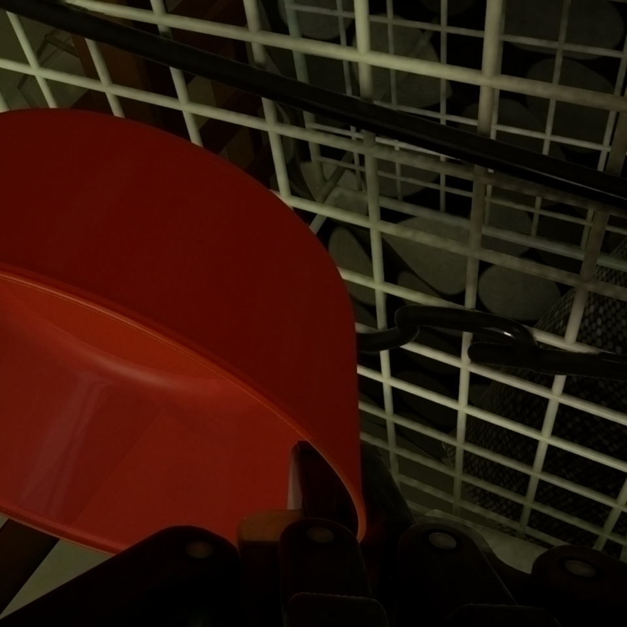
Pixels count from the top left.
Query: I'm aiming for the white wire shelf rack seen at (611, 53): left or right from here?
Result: right
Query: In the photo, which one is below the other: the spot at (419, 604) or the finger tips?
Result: the spot at (419, 604)
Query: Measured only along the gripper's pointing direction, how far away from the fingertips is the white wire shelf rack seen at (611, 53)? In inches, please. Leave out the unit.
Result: 8.5
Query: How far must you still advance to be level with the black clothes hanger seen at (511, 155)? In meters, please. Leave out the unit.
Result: 0.017
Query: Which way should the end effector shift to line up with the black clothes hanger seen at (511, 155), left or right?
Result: right
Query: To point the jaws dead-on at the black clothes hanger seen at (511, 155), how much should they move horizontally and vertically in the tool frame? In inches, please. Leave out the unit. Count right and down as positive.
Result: 1.5, -2.6
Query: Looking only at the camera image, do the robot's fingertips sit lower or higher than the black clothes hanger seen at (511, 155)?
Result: lower
